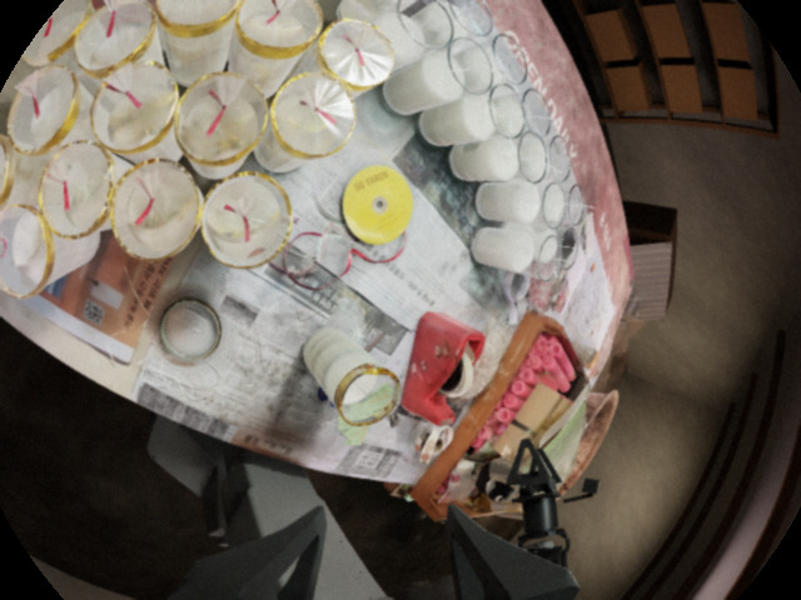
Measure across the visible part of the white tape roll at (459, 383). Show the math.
True size ≈ 7.3 cm
Edge pixels: (448, 397), (471, 362)
Size in pixels = sqrt((471 - 448)^2 + (397 - 362)^2) = 42 px
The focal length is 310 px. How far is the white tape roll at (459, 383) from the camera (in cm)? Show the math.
Distance = focal length * true size / size in pixels = 310 * 7.3 / 42 = 53.9 cm
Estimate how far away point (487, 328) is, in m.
0.680
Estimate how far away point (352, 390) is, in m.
0.391
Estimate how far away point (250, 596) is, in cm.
4.6
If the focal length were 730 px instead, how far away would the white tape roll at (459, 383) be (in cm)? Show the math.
Distance = focal length * true size / size in pixels = 730 * 7.3 / 42 = 126.9 cm
